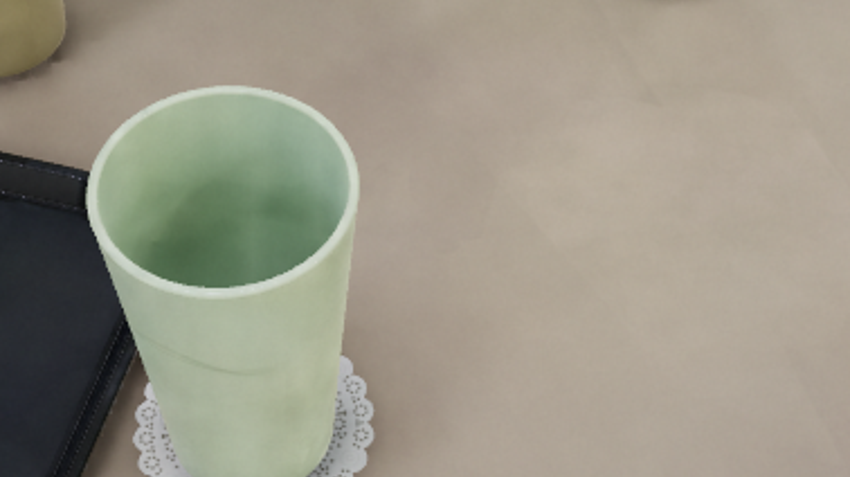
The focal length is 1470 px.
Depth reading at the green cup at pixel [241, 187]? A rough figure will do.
~54 cm
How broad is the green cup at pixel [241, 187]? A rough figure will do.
~8 cm
